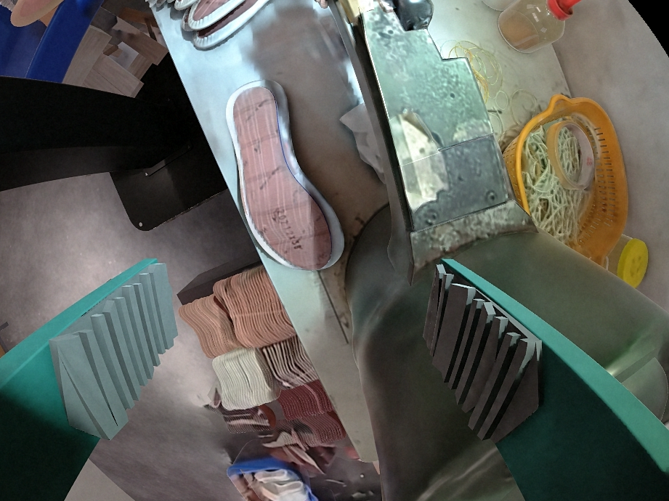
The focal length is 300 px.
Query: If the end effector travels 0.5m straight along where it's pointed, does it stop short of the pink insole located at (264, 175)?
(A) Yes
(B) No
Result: B
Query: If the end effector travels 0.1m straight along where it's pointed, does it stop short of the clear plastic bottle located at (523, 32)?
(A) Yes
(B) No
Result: A
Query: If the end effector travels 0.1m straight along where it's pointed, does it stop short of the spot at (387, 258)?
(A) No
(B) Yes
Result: B
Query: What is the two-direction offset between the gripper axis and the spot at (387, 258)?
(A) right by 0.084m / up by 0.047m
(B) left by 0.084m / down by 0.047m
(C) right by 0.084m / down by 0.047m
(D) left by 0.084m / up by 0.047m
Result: C
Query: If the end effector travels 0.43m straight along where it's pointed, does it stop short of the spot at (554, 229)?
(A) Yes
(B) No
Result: B
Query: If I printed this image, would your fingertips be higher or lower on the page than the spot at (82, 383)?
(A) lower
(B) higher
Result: B
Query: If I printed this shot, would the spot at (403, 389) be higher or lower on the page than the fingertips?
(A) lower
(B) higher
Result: A
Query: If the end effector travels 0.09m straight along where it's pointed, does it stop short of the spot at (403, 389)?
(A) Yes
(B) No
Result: B
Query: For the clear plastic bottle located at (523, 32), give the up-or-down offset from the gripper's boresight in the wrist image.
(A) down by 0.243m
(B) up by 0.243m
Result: B
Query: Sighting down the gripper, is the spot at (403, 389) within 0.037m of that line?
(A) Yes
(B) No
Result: B
